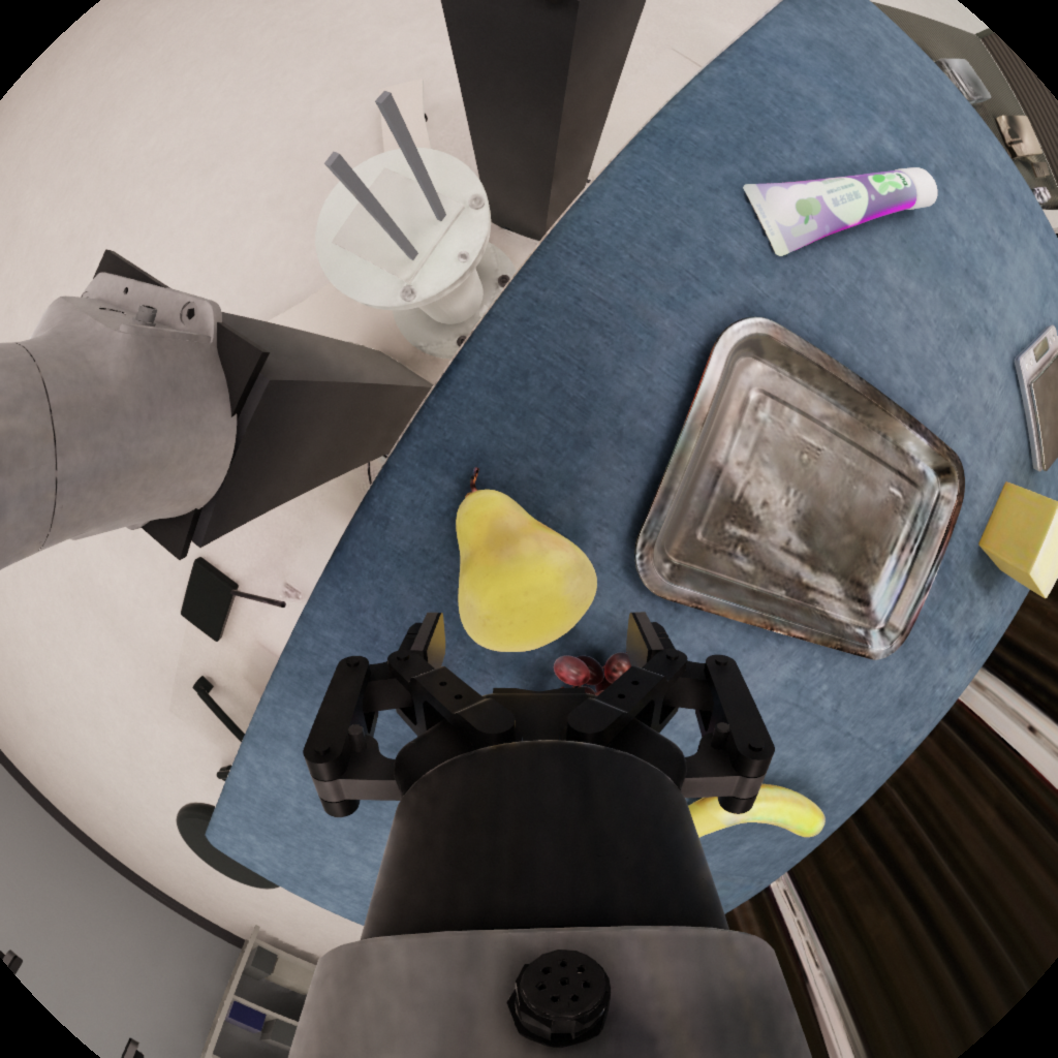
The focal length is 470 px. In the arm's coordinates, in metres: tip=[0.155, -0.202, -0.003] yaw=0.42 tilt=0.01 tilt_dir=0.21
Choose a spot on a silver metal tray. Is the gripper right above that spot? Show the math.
Silver metal tray: pixel (782, 538)
Going straight down, the gripper lands at: (535, 621)
Gap right in the image ~ 0.172 m
Gap up in the image ~ 0.017 m
Image right, in the arm's axes = (cos(yaw), sin(yaw)) = (cos(0.42), sin(0.42)) = (0.913, 0.408)
Image up, in the arm's axes = (-sin(yaw), cos(yaw)) = (-0.408, 0.913)
Move = gap right * image right + gap up * image up = 0.172 * (0.913, 0.408) + 0.017 * (-0.408, 0.913) = (0.150, 0.086) m
New position = tip + move = (0.155, -0.202) + (0.150, 0.086) = (0.305, -0.116) m
Distance to move = sqrt(0.150**2 + 0.086**2) = 0.173 m
Lined up (within 0.02 m)? 0.173 >= 0.02, so no
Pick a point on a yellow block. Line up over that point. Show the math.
Yellow block: pixel (1014, 549)
Going straight down, the gripper lands at: (535, 621)
Gap right in the image ~ 0.431 m
Gap up in the image ~ 0.017 m
Image right, in the arm's axes = (cos(yaw), sin(yaw)) = (cos(0.42), sin(0.42)) = (0.913, 0.408)
Image up, in the arm's axes = (-sin(yaw), cos(yaw)) = (-0.408, 0.913)
Move = gap right * image right + gap up * image up = 0.431 * (0.913, 0.408) + 0.017 * (-0.408, 0.913) = (0.387, 0.191) m
New position = tip + move = (0.155, -0.202) + (0.387, 0.191) = (0.542, -0.011) m
Distance to move = sqrt(0.387**2 + 0.191**2) = 0.432 m
Lined up before the move (within 0.02 m)? 0.432 >= 0.02, so no
